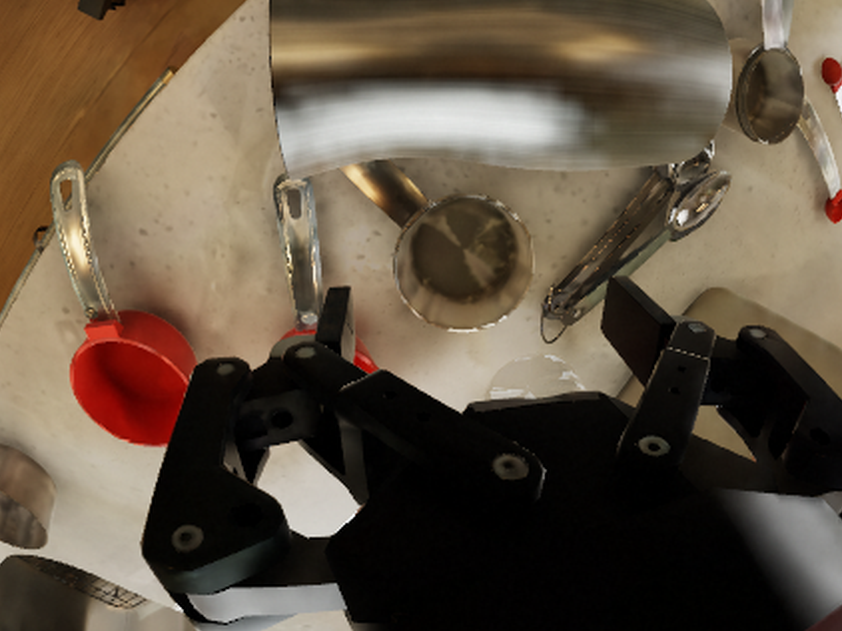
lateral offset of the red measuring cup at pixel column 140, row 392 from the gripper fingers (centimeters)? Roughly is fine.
left 18 centimeters
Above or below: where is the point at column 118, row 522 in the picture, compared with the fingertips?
below
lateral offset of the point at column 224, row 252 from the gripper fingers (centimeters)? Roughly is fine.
left 11 centimeters
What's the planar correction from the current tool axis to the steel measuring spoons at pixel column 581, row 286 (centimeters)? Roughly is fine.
right 8 centimeters / down 4 centimeters
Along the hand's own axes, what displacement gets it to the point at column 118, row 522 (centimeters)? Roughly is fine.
left 26 centimeters / down 24 centimeters / forward 7 centimeters
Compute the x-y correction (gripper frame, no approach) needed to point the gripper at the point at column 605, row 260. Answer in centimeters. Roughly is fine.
right 9 centimeters / down 2 centimeters
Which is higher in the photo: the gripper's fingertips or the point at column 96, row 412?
the gripper's fingertips
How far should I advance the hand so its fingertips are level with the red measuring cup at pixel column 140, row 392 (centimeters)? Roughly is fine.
6 centimeters
